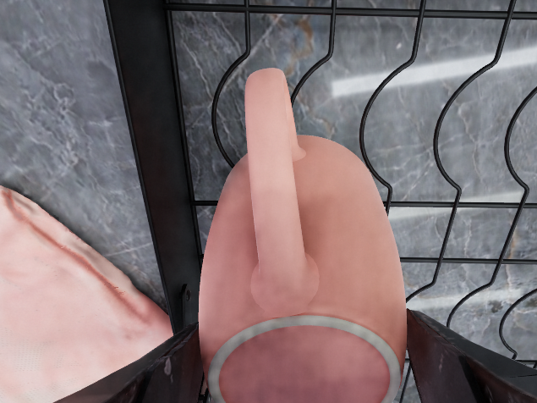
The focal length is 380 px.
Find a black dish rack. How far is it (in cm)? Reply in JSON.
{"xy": [145, 43], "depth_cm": 13.9}
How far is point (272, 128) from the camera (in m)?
0.12
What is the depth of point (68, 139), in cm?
21.0
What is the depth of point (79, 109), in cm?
20.1
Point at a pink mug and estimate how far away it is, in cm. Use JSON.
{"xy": [291, 266], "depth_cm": 10.2}
